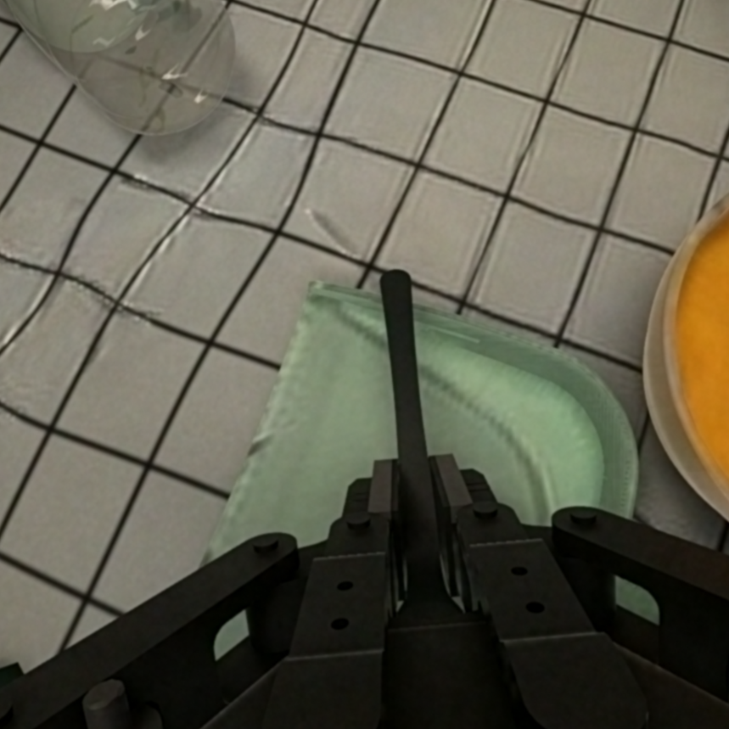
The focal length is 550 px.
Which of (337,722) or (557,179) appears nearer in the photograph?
(337,722)

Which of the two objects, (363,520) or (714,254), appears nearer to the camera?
(363,520)

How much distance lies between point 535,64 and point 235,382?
0.596 feet

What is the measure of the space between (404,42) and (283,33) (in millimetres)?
53

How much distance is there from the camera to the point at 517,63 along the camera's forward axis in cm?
23.4

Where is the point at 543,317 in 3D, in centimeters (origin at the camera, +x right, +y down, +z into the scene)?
(6.7, -1.7, 20.3)

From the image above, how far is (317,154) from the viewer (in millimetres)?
229

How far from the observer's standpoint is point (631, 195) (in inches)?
8.37

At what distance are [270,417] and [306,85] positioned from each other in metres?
0.143

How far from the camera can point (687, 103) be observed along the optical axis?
222mm

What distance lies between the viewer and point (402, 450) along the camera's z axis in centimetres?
15.3

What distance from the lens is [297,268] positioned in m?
0.215

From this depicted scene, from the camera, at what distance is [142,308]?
8.44 inches

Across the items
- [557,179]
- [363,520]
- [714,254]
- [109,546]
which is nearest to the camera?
[363,520]

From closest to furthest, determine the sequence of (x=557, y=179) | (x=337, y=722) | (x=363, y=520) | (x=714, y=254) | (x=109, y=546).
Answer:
(x=337, y=722), (x=363, y=520), (x=714, y=254), (x=109, y=546), (x=557, y=179)

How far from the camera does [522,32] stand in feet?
0.781

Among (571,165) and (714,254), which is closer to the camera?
(714,254)

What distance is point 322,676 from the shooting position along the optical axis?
0.061 m

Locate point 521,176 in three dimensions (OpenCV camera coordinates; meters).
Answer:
(0.063, -0.075, 0.219)

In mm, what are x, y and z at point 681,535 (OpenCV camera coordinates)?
(106, 57, 179)

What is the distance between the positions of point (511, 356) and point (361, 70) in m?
0.141

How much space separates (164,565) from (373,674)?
150 mm

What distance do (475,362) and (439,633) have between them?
12.9cm
